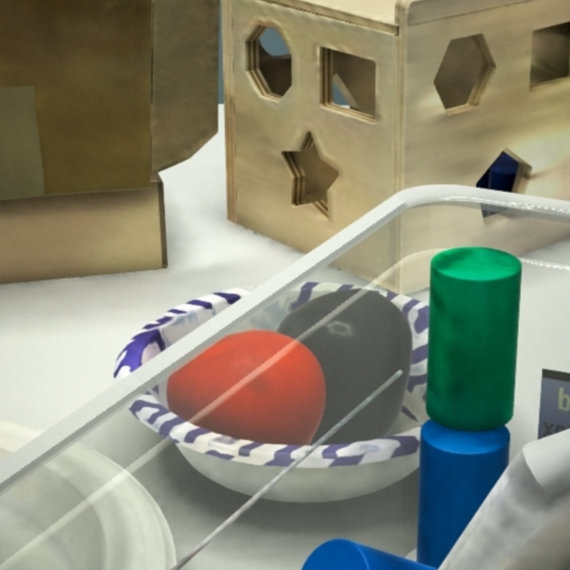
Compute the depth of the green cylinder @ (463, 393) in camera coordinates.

18.9 in

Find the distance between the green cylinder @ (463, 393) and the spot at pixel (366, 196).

10.4 in

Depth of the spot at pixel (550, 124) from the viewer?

30.0 in

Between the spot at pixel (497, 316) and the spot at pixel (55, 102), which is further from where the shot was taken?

The spot at pixel (55, 102)

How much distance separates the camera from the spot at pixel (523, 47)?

28.8 in

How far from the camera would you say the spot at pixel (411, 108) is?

27.4 in

